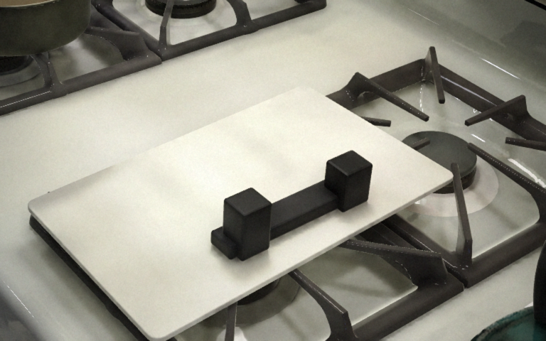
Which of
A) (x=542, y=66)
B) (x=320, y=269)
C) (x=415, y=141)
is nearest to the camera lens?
(x=320, y=269)

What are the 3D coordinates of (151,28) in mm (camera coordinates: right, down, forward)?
(-132, -156, 1118)

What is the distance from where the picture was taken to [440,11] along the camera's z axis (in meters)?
1.09

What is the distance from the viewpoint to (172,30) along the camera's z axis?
1.11 m

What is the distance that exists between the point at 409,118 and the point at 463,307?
0.30 metres

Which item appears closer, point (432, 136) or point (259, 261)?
point (259, 261)

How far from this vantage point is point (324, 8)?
113.1cm

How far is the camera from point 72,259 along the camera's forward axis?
75.6 centimetres

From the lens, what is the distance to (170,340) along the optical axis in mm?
697

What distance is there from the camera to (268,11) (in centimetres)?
116.5

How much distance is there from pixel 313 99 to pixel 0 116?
0.28m

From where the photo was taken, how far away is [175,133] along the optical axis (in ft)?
3.00

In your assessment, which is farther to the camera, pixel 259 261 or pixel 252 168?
pixel 252 168

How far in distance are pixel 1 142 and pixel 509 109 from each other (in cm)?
45.4

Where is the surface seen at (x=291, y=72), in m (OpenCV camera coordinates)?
(0.018, -0.097, 1.012)

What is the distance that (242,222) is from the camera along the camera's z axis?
701 millimetres

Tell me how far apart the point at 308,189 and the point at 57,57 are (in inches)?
15.62
